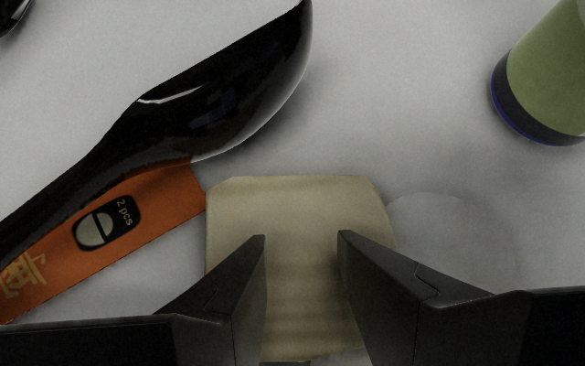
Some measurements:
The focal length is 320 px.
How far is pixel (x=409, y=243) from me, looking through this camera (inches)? Depth: 4.8 in.
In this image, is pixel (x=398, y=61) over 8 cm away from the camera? yes
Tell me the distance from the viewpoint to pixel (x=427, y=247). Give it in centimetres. Maybe 12.3 cm.
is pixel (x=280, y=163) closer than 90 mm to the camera no
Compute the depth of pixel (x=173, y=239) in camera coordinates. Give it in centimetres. It's about 12.2 cm away.
